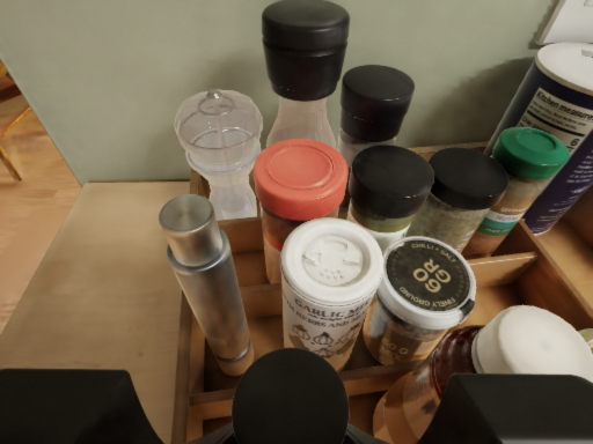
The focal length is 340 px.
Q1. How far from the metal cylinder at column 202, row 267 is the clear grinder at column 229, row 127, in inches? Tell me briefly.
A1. Estimated: 4.8 inches.

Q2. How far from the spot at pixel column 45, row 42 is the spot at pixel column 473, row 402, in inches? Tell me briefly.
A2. Estimated: 13.9 inches.

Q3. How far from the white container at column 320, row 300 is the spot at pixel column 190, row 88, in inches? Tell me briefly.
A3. Estimated: 9.4 inches.

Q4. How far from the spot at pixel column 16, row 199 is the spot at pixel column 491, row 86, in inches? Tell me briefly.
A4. Estimated: 78.8 inches.

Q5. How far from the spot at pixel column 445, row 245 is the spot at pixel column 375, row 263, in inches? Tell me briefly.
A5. Estimated: 2.5 inches.

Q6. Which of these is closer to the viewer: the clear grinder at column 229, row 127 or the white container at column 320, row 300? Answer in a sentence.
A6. The white container sits closer.

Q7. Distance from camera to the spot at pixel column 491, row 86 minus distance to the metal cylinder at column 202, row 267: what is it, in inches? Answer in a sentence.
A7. That's about 7.0 inches.

